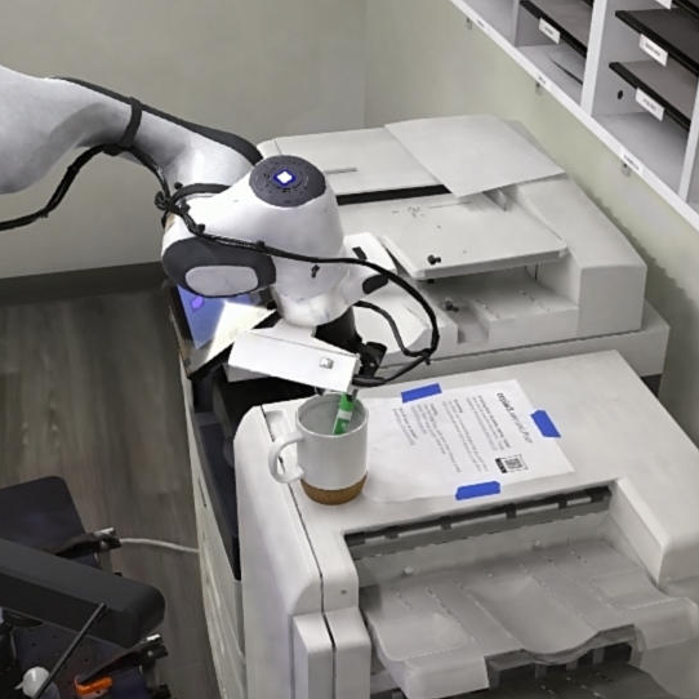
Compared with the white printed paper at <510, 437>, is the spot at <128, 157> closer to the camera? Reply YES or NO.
YES.
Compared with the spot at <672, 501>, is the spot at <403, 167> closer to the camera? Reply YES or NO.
NO.
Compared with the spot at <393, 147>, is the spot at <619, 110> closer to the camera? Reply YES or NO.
YES.
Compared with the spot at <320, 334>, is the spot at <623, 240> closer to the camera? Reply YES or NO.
NO.
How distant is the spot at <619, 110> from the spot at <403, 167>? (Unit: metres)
0.53 metres.
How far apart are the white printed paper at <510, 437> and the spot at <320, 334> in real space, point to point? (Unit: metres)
0.44 metres.
